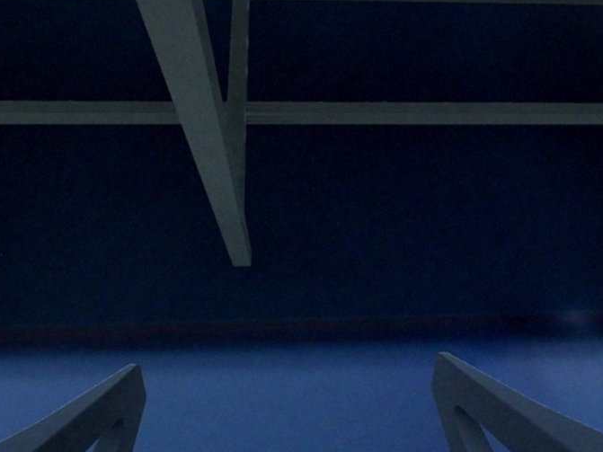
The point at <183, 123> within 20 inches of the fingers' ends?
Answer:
yep
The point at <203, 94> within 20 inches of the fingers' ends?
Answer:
yep
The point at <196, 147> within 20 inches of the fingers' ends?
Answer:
yep
